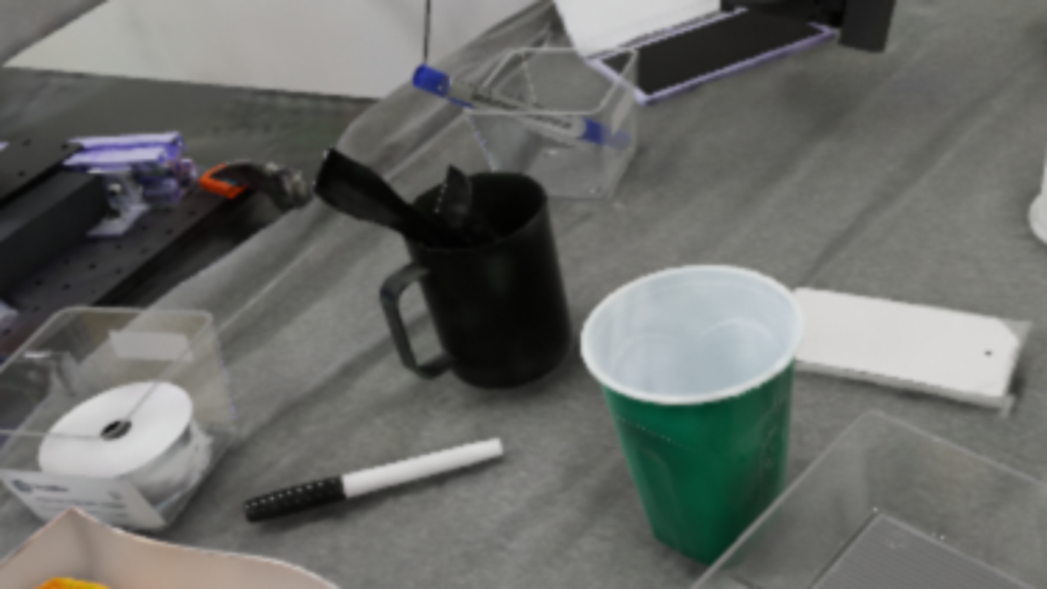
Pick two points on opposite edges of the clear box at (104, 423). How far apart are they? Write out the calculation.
Real size ≈ 13.5 cm
Opposite edges: (25, 503), (211, 317)
Size in pixels = √((211 − 25)² + (503 − 317)²) = 263 px
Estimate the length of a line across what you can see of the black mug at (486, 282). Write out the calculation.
Real size ≈ 10.0 cm
Opposite edges: (379, 303), (560, 268)
Size in pixels = √((560 − 379)² + (303 − 268)²) = 184 px
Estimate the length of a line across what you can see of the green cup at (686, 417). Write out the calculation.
Real size ≈ 8.7 cm
Opposite edges: (619, 444), (795, 374)
Size in pixels = √((795 − 619)² + (444 − 374)²) = 189 px
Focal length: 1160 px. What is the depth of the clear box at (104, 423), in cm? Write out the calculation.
Depth = focal length × real size / size in pixels = 1160 × 13.5 / 263 = 59.5 cm
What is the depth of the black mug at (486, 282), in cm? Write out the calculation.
Depth = focal length × real size / size in pixels = 1160 × 10.0 / 184 = 63.0 cm
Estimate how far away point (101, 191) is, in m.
0.860
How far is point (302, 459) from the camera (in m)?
0.648
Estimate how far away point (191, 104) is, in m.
1.076
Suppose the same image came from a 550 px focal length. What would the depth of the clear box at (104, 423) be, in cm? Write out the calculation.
Depth = focal length × real size / size in pixels = 550 × 13.5 / 263 = 28.2 cm
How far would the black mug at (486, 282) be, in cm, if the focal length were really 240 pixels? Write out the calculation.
Depth = focal length × real size / size in pixels = 240 × 10.0 / 184 = 13.0 cm
